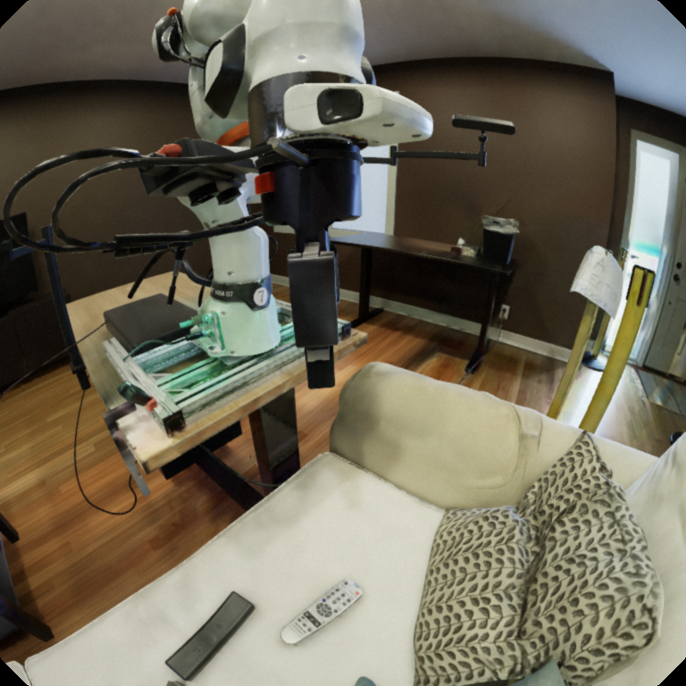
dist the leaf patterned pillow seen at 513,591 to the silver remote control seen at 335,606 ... 28.6 centimetres
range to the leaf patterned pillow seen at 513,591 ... 32.5 centimetres
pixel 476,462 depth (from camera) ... 60.1 centimetres
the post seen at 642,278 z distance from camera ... 56.4 centimetres
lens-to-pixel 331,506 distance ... 62.0 centimetres
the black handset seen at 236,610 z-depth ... 37.4 centimetres
